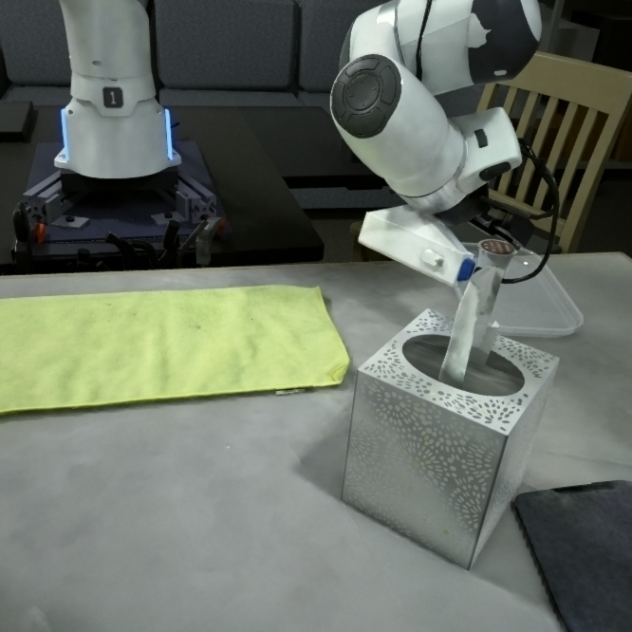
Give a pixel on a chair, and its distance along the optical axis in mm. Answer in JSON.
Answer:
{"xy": [549, 75], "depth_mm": 1734}

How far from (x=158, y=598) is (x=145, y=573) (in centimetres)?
2.3

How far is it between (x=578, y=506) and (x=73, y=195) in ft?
2.726

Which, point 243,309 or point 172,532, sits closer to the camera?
point 172,532

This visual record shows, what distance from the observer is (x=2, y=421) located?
577 millimetres

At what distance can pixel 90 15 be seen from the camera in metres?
0.857

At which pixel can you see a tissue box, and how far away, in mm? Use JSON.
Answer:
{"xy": [407, 432], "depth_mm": 458}

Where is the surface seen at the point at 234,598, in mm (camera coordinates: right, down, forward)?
(-55, 190, 445)

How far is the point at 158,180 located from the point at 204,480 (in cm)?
60.1

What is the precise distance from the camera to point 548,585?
0.471m

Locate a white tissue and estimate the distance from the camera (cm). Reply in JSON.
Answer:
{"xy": [470, 322], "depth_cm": 43.7}

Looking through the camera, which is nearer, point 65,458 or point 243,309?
point 65,458

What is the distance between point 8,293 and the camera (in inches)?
30.06

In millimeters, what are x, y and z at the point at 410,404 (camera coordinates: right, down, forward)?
(64, 60, 446)

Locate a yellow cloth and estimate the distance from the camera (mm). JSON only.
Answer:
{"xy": [246, 339], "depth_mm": 706}

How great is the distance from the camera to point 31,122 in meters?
1.423

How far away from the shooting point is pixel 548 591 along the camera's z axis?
0.469 metres

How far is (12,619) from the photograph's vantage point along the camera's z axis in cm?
42.0

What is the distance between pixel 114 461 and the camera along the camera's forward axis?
546 mm

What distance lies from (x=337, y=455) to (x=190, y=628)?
0.196 meters

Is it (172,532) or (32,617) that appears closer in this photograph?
(32,617)
